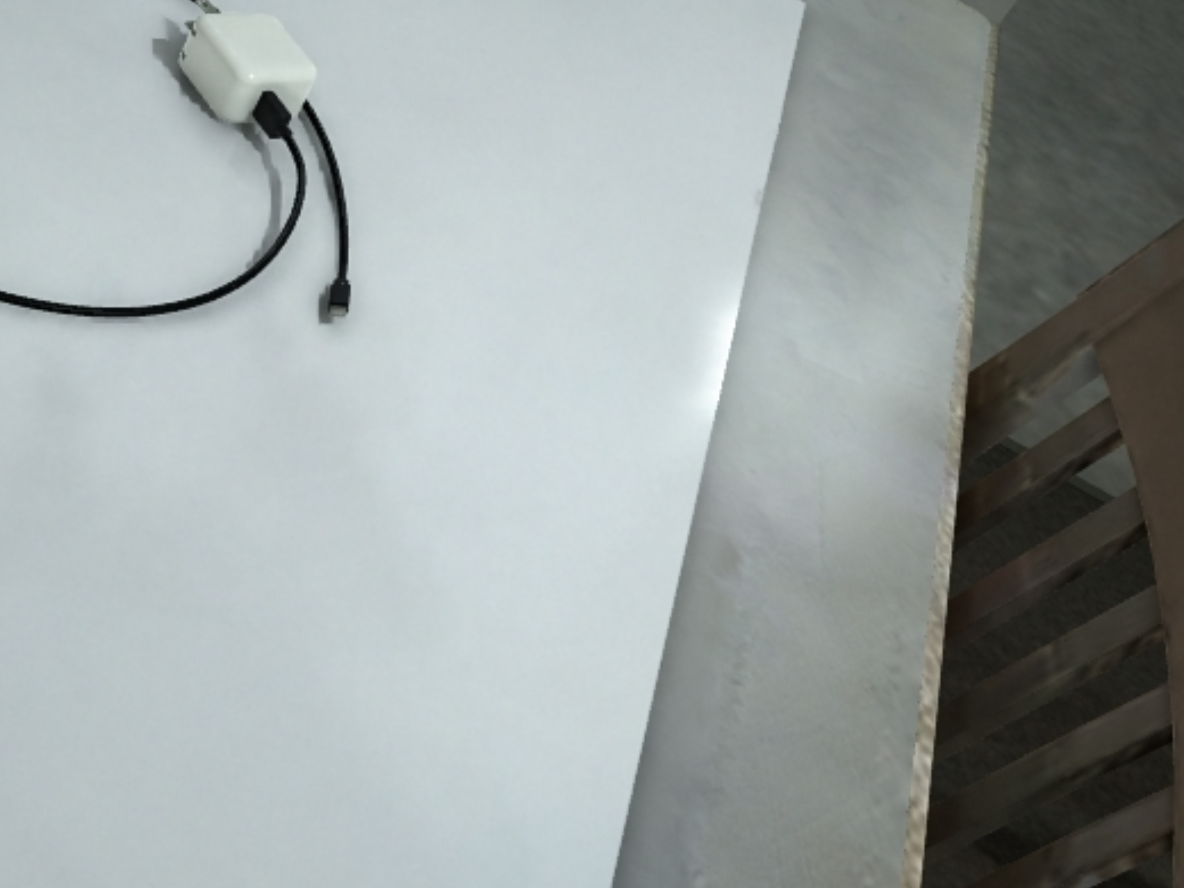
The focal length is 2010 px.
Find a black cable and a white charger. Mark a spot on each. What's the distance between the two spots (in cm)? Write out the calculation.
Black cable: at (269, 258), depth: about 79.0 cm
White charger: at (228, 64), depth: about 84.6 cm
Gap in the image plane: about 8.6 cm
Depth gap = 84.6 - 79.0 = 5.6 cm
Total distance = sqrt(gap in the image plane^2 + depth gap^2) = sqrt(8.6^2 + 5.6^2) = 10.3 cm
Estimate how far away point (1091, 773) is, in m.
0.81
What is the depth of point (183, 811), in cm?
59.3
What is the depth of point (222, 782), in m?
0.61
